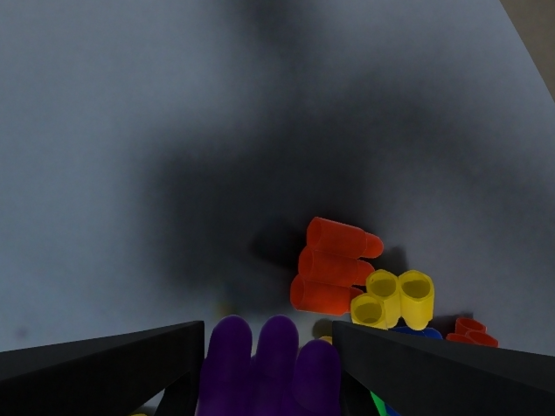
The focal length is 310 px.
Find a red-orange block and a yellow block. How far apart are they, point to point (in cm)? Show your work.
Red-orange block: at (315, 282), depth ≈ 14.0 cm
Yellow block: at (398, 301), depth ≈ 14.0 cm
Difference in the image plane ≈ 3.9 cm
Depth difference = 14.0 - 14.0 = 0.0 cm
Distance = √(difference in the image plane² + depth difference²) = √(3.9² + 0.0²) = 3.9 cm
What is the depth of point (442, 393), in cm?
3.5
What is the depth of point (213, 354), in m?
0.080
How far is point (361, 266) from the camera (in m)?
0.146
